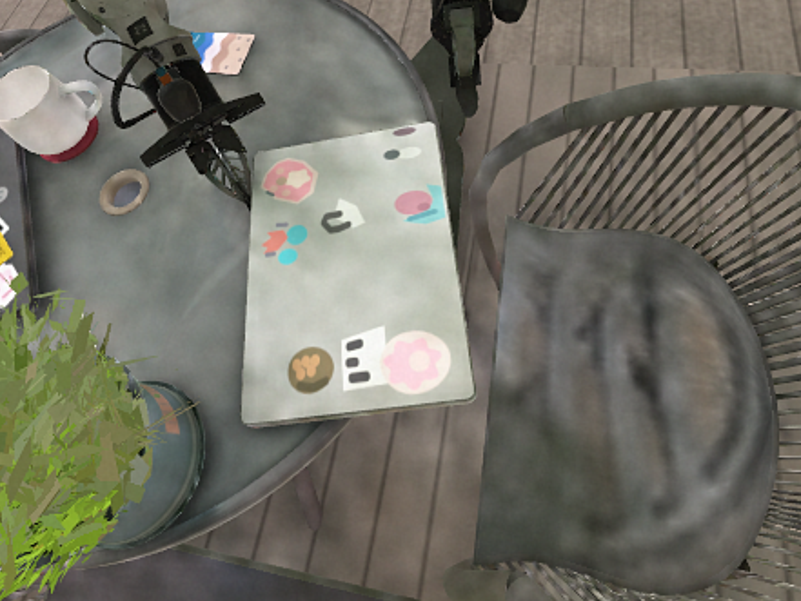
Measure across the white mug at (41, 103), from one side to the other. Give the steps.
Real size ≈ 9.7 cm
Edge pixels: (17, 143), (57, 78)
Size in pixels = √((57 - 17)² + (143 - 78)²) = 76 px
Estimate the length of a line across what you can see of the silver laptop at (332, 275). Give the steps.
Real size ≈ 22.1 cm
Edge pixels: (247, 285), (457, 261)
Size in pixels = √((457 - 247)² + (285 - 261)²) = 211 px
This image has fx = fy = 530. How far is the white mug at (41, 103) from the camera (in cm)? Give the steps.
Depth = focal length · real size / size in pixels = 530 · 9.7 / 76 = 67.6 cm
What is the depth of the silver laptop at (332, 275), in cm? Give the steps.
Depth = focal length · real size / size in pixels = 530 · 22.1 / 211 = 55.5 cm
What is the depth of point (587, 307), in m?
0.816
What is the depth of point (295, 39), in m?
0.752
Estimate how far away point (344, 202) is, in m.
0.585
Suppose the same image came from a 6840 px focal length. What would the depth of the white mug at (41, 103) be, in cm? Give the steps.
Depth = focal length · real size / size in pixels = 6840 · 9.7 / 76 = 873.0 cm
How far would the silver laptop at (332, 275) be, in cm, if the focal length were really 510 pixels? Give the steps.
Depth = focal length · real size / size in pixels = 510 · 22.1 / 211 = 53.4 cm
